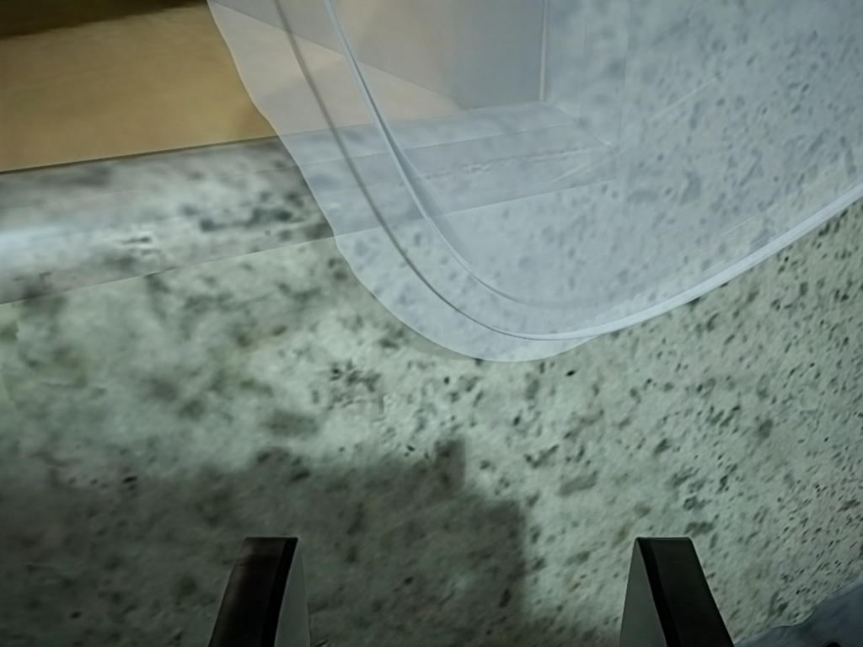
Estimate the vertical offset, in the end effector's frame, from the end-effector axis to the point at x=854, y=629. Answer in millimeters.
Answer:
Move 243 mm down.
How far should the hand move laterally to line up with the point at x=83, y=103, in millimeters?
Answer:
From here, 153 mm left.
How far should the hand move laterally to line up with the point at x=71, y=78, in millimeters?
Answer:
From here, 180 mm left.
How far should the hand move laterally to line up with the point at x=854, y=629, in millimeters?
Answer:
From here, 208 mm right.
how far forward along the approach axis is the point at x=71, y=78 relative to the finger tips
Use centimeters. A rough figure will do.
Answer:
Roughly 32 cm.
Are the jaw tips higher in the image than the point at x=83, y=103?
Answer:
No.
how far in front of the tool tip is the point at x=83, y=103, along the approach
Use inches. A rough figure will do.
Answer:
It's 11 in.
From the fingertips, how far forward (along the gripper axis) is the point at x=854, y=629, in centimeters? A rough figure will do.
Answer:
Close to 21 cm.
